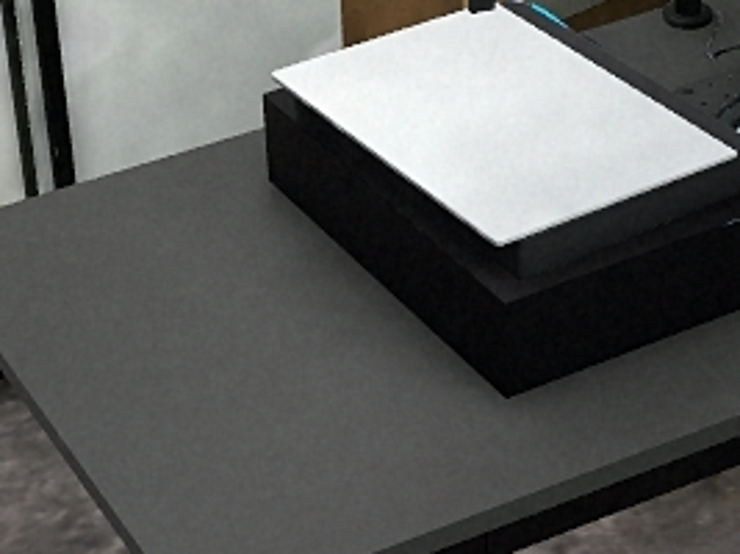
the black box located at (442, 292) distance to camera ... 1.95 m
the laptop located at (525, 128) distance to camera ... 1.99 m
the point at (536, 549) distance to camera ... 3.08 m
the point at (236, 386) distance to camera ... 1.94 m
